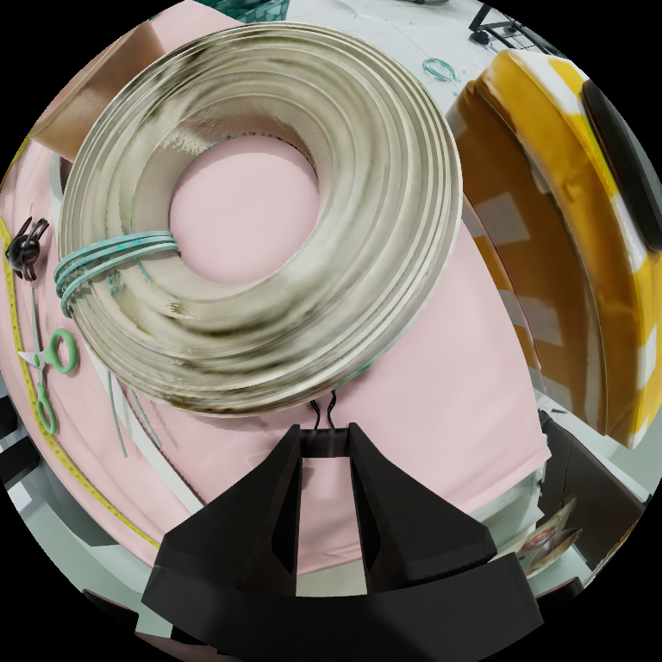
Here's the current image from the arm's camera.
Which sits further from the lens, the yellow measuring tape at (140, 534) or the black binder clip at (338, 443)?
yellow measuring tape
depth of point (571, 369)
Report lengths in metres. No need to be exact. Just the number.
0.14
Please identify which of point (162, 159) and the white strip at (121, 409) is nearest the camera.
point (162, 159)
Tell me how far into the scene point (249, 104) sits, measured from the camera. Report lengths in metres. No need to be exact. Just the number.
0.07
Is point (296, 259) less than 0.03 m out from the lens?
Nope.
How far is point (513, 159) beyond point (450, 226) as seen from the camera, in metres? No need to be exact. Just the number.
0.03
